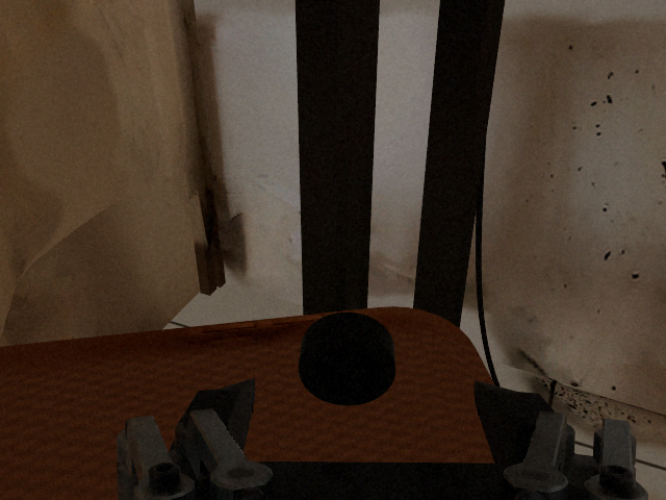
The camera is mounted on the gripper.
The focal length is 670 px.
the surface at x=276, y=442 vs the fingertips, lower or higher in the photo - lower
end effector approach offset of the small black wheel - 47 mm
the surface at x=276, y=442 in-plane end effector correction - 34 mm left and 37 mm down
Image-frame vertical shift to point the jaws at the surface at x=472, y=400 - down
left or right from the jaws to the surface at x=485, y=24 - right
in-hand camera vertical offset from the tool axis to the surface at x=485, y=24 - 165 mm up
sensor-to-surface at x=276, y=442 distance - 274 mm
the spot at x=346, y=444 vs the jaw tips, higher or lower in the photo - lower
